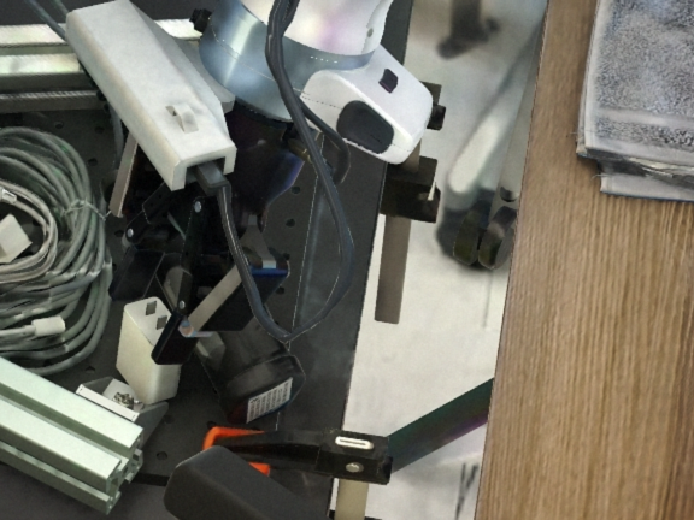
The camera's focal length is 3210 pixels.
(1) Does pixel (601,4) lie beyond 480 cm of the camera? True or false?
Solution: False
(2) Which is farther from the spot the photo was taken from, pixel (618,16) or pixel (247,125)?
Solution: My answer is pixel (618,16).
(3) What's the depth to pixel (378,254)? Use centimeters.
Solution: Looks like 283 cm.
